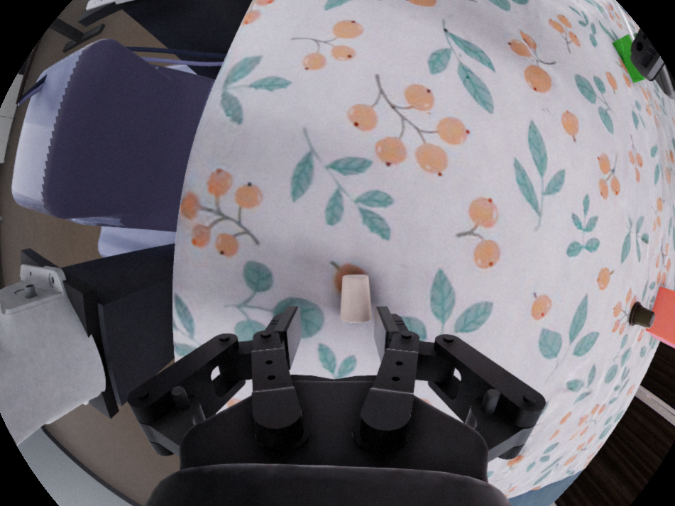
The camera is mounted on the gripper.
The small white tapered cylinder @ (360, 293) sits 15 cm from the camera.
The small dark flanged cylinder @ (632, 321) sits 16 cm from the camera.
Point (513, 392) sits 6 cm from the camera.
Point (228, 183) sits 16 cm from the camera.
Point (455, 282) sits 17 cm from the camera.
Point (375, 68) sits 15 cm from the camera.
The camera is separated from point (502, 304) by 17 cm.
